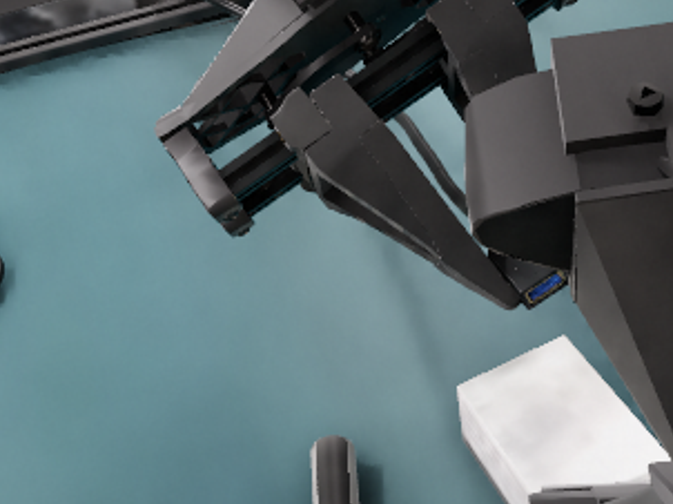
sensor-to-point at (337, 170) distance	35.9 cm
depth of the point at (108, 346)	49.0 cm
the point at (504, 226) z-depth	18.6 cm
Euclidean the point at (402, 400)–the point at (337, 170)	12.3 cm
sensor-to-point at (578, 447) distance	37.8 cm
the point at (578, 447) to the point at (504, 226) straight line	21.0 cm
